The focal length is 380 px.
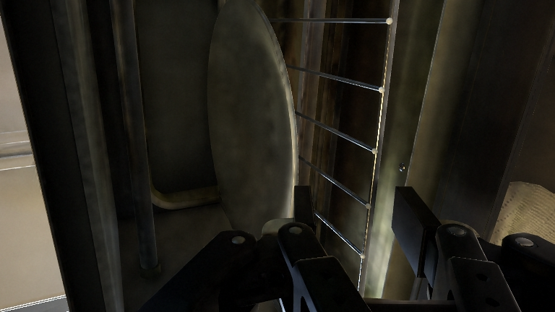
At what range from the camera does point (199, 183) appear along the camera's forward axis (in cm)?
37.8

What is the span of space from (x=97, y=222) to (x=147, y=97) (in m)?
0.168

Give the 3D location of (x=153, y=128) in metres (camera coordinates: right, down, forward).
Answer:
(-0.111, -0.024, 0.338)

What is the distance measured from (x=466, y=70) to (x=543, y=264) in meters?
0.097

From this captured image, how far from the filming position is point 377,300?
95 millimetres

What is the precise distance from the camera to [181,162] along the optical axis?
36.1cm

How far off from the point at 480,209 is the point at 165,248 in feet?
0.800

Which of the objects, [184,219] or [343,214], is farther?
[184,219]

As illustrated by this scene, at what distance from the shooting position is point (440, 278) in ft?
0.363

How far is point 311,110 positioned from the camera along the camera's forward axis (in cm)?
27.7

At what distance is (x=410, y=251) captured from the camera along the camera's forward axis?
144mm

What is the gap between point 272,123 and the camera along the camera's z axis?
233mm

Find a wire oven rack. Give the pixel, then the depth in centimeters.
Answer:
[363,272], 16.7 centimeters

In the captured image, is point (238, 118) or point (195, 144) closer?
point (238, 118)

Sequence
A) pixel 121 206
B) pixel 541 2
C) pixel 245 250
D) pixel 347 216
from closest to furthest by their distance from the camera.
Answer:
pixel 245 250 → pixel 541 2 → pixel 347 216 → pixel 121 206

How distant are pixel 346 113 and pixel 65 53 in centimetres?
18.1

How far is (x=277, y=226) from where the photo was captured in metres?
0.135

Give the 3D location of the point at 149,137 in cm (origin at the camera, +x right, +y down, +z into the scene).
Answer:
(-11.5, -1.7, 34.0)
